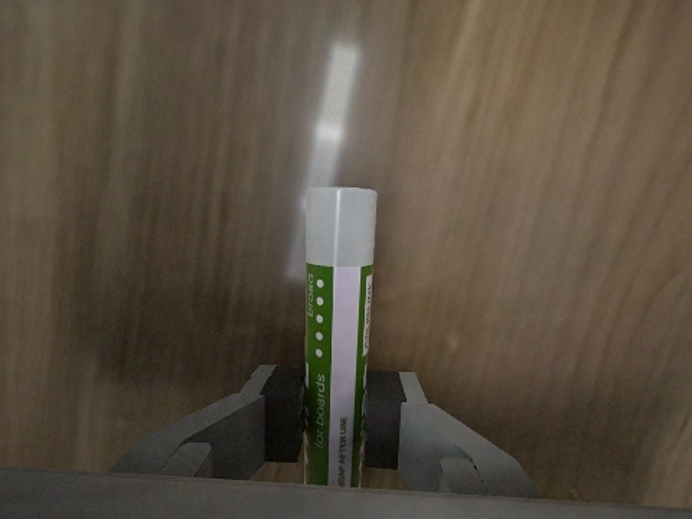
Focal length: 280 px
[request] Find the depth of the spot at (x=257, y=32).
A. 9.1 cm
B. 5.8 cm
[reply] A
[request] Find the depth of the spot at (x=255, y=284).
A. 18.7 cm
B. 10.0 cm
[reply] B
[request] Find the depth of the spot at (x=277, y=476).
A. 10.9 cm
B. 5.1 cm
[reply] A
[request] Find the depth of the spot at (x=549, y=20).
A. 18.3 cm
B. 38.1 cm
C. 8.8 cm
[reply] C
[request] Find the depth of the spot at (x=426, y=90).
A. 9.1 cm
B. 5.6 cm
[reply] A
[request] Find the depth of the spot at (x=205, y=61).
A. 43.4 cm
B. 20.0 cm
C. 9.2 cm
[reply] C
